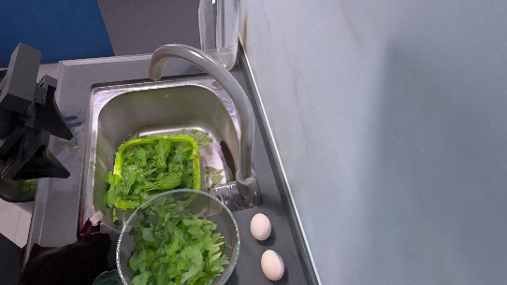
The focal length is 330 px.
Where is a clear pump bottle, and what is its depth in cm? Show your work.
Position in the image: (217, 16)
Edges: (199, 22), (239, 24)
Size in pixels = √((239 - 199)² + (24 - 22)²) = 40 px
Actual size ≈ 10.6 cm
Distance = focal length · actual size / size in pixels = 330 · 10.6 / 40 = 87.5 cm
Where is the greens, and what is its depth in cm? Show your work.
Position in the image: (168, 273)
Edges: (131, 229), (216, 281)
Size in pixels = √((216 - 131)² + (281 - 229)²) = 100 px
Actual size ≈ 17.6 cm
Distance = focal length · actual size / size in pixels = 330 · 17.6 / 100 = 58.1 cm
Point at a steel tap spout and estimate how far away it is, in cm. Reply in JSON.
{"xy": [242, 198], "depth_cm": 73.0}
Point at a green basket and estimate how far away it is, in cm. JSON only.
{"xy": [116, 178], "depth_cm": 88.1}
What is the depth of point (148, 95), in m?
0.990
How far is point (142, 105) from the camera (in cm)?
101.3
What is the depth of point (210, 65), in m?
0.501
